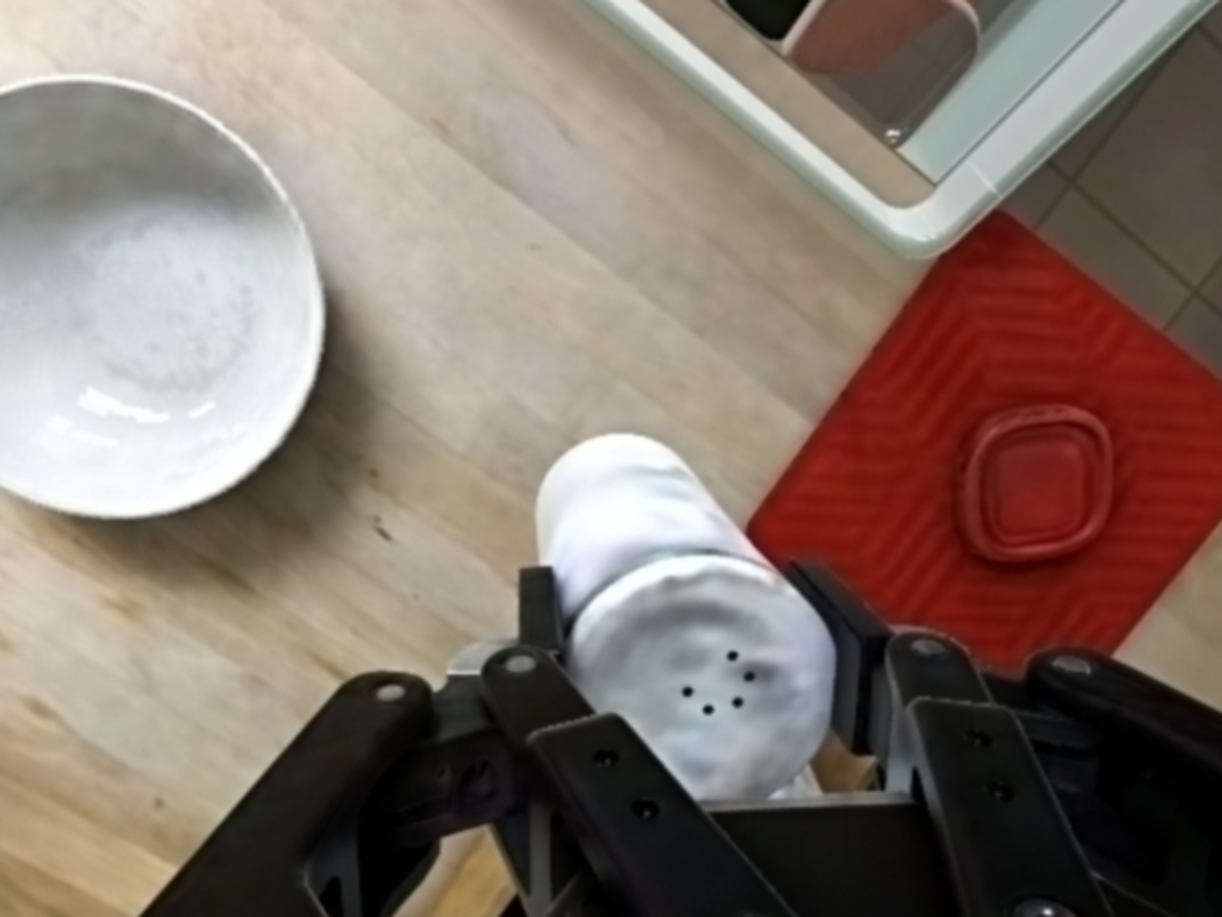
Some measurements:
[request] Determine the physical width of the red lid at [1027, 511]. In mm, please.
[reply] 68
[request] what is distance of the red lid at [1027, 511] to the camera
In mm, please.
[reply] 341
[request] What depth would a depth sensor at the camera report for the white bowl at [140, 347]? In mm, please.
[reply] 303
